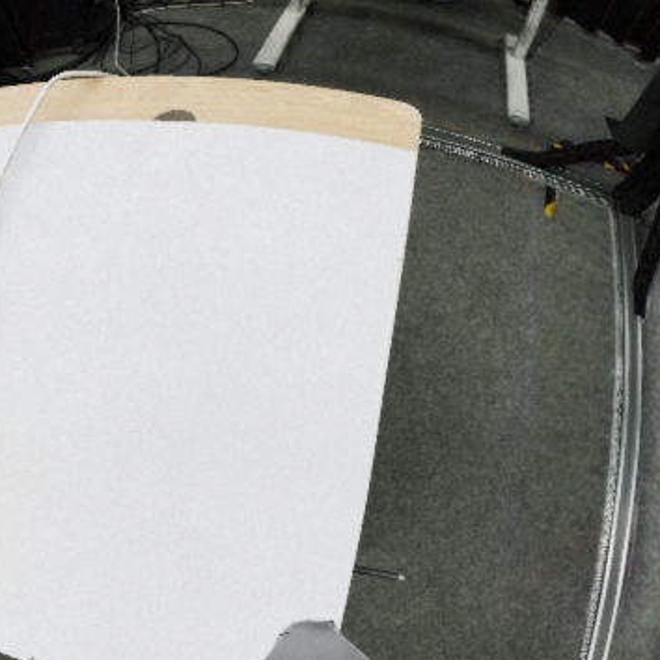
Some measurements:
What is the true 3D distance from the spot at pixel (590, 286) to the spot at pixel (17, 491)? 1.313 meters
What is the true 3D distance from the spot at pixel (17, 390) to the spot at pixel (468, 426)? 0.899 meters
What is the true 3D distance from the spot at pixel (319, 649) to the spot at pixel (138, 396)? 0.338 meters
